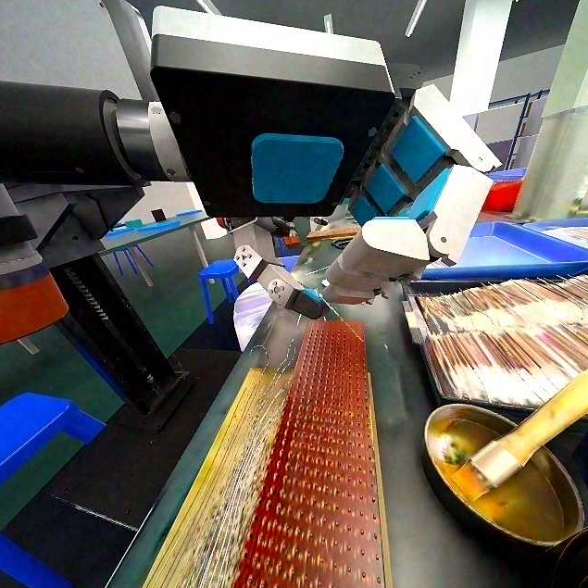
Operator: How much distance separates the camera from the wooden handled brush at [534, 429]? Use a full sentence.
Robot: The wooden handled brush at [534, 429] sits 131 millimetres from the camera.
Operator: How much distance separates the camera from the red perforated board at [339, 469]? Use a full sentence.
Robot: The red perforated board at [339, 469] is at a depth of 142 millimetres.
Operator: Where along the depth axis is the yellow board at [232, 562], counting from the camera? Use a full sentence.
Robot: The scene depth at the yellow board at [232, 562] is 120 millimetres.
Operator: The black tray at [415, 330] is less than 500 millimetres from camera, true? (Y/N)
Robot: Y.
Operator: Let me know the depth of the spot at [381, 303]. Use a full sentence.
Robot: The spot at [381, 303] appears at a camera distance of 337 millimetres.
